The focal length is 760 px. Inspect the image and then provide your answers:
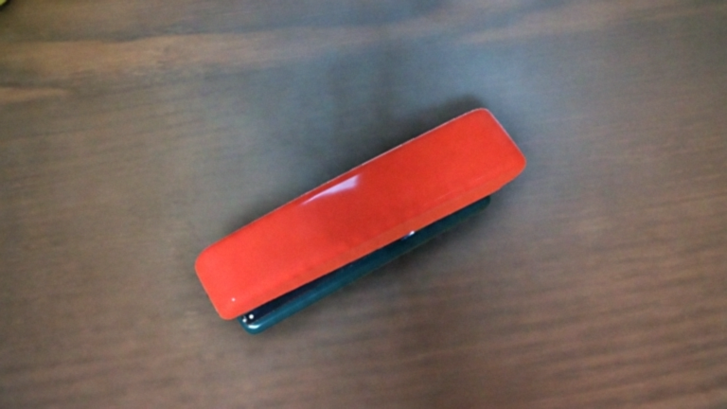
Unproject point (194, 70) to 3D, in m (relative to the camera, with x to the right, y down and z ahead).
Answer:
(-0.062, -0.049, 0.275)

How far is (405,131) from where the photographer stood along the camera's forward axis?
0.265 m

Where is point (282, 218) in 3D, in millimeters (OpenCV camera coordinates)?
(-23, 4, 210)

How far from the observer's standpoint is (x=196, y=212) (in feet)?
0.832

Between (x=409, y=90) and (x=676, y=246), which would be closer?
(x=676, y=246)

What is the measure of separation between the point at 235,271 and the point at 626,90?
6.14 inches

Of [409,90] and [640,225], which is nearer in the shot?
[640,225]

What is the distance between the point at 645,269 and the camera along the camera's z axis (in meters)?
0.244

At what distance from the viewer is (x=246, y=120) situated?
0.876 ft

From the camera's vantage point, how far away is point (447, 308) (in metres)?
0.240

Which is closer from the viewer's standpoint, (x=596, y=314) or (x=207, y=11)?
(x=596, y=314)

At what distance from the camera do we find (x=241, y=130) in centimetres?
26.5

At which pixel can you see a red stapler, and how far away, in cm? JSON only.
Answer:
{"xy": [331, 222], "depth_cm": 21.1}

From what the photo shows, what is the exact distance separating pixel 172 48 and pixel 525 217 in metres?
0.142

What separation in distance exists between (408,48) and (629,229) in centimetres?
10.1

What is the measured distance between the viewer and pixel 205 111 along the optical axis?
0.881ft

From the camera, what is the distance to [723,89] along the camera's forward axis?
0.884ft

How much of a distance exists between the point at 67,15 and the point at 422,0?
0.440 ft
